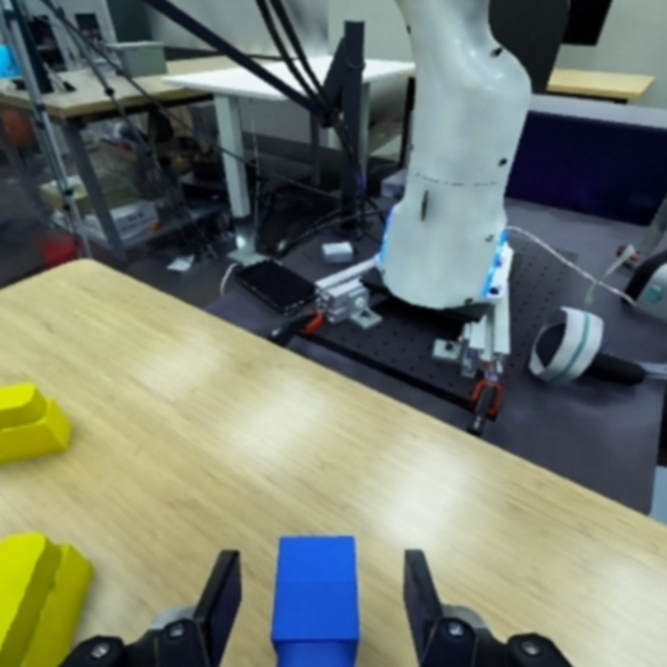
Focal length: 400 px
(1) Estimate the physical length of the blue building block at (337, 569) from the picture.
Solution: 0.031m
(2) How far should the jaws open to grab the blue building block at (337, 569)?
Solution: 0.018m
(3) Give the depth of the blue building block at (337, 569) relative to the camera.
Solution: 0.156m
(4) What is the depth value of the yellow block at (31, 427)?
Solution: 0.324m
